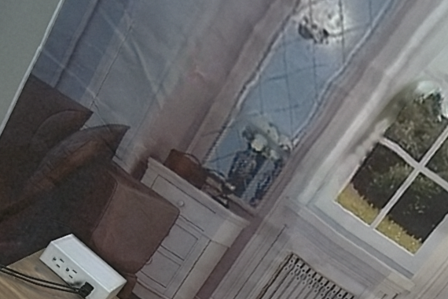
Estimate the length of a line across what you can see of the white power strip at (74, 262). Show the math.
Real size ~ 14.9 cm
Opposite edges: (51, 242), (114, 297)
Size in the image = sqrt((114 - 51)**2 + (297 - 242)**2) = 84 px
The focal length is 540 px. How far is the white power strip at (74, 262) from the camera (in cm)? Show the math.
Depth = focal length * real size / size in the image = 540 * 14.9 / 84 = 95.8 cm
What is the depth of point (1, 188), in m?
1.02
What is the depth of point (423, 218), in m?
0.91
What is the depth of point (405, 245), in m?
0.93
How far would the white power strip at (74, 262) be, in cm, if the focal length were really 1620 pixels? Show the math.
Depth = focal length * real size / size in the image = 1620 * 14.9 / 84 = 287.4 cm
